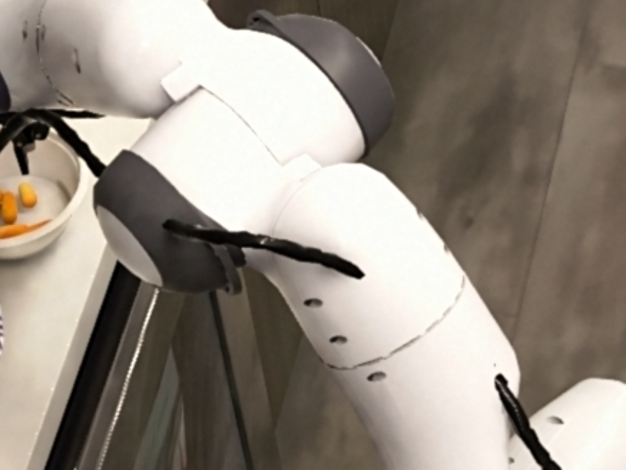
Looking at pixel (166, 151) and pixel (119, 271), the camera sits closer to pixel (166, 151).
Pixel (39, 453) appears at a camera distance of 2.14 m.
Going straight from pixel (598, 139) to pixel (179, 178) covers 1.87 m.
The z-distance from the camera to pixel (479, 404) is 1.61 m.
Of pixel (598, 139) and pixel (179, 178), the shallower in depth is pixel (179, 178).
